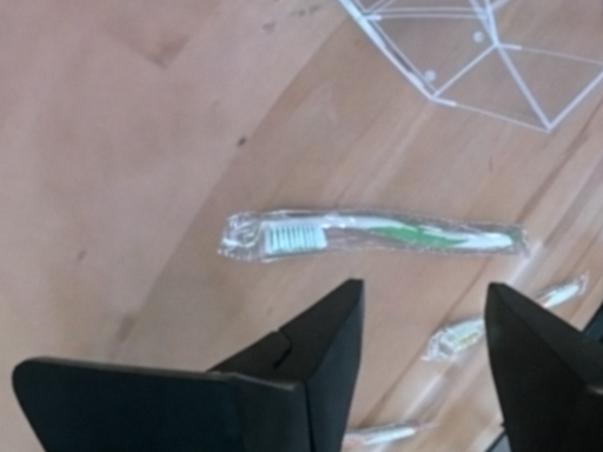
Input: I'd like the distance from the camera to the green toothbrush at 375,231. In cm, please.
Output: about 21.9cm
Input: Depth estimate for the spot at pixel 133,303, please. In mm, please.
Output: about 194mm
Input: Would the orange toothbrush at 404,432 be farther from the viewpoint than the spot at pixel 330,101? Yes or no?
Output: yes
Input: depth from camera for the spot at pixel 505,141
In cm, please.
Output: about 25.0cm
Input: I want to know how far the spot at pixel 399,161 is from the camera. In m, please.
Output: about 0.226m
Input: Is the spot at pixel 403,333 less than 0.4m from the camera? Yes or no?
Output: yes
